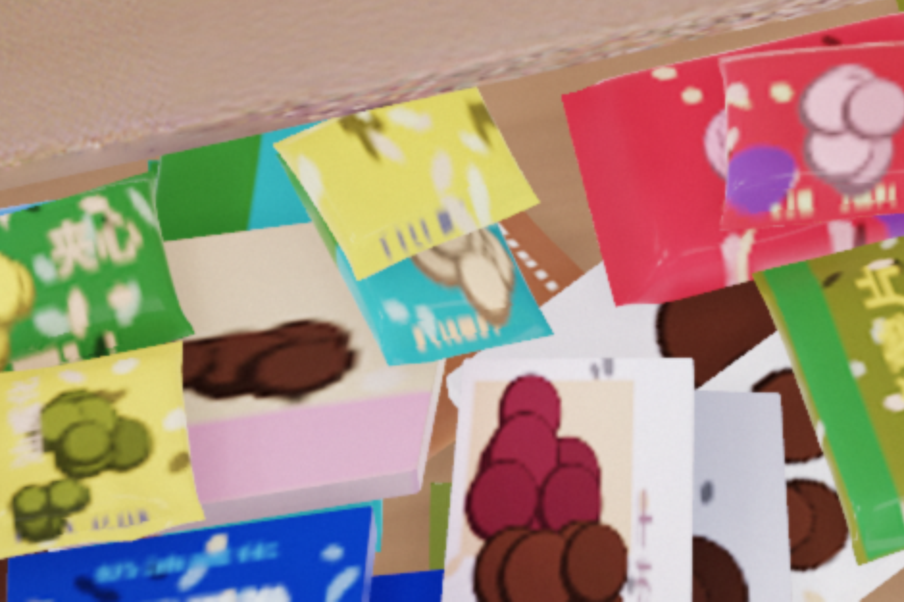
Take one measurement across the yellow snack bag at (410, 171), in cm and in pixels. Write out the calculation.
True size ≈ 6.0 cm
Edges: (319, 210), (499, 134)
Size in pixels = √((499 − 319)² + (210 − 134)²) = 195 px
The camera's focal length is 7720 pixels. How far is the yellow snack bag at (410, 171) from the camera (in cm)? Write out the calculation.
Depth = focal length × true size / size in pixels = 7720 × 6.0 / 195 = 237.5 cm
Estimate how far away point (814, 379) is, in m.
2.42
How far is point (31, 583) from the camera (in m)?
2.36
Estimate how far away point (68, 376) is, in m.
2.35
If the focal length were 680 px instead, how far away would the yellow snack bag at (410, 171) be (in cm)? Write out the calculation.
Depth = focal length × true size / size in pixels = 680 × 6.0 / 195 = 20.9 cm
